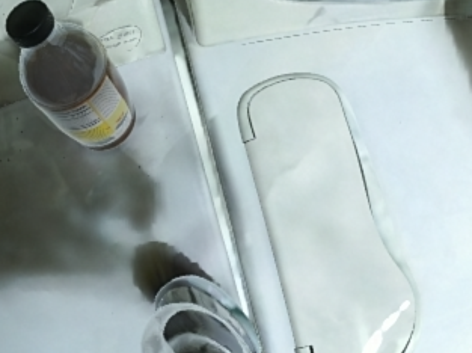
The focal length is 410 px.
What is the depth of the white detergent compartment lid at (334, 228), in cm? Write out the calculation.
Physical size: about 9.9 cm
Opposite edges: (271, 245), (373, 219)
Size in the image = sqrt((373 - 271)^2 + (245 - 219)^2) = 105 px
Depth = focal length * physical size / size in the image = 410 * 9.9 / 105 = 38.7 cm
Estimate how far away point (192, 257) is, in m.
0.376
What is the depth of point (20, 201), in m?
0.385
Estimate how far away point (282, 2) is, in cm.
37.2
